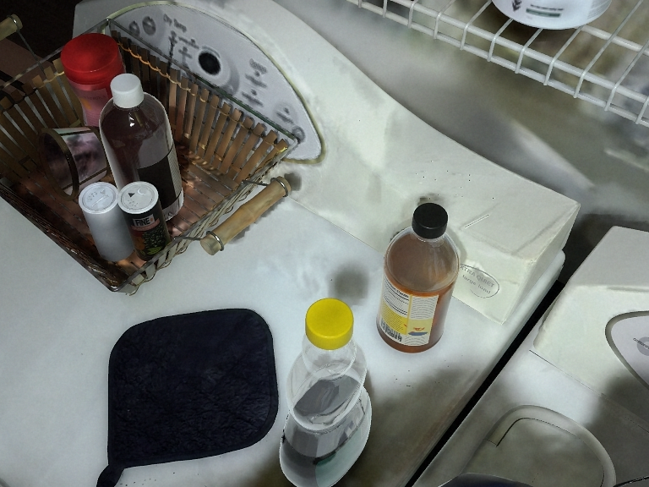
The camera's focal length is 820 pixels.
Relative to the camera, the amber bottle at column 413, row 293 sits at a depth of 744 mm.
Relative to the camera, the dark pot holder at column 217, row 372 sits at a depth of 809 mm.
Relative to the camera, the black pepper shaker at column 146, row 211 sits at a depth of 824 mm.
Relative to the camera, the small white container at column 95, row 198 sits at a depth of 835 mm.
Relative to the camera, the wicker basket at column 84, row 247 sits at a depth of 908 mm.
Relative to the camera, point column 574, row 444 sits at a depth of 770 mm.
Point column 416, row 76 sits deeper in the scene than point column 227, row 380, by 403 mm.
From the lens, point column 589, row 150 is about 1115 mm away.
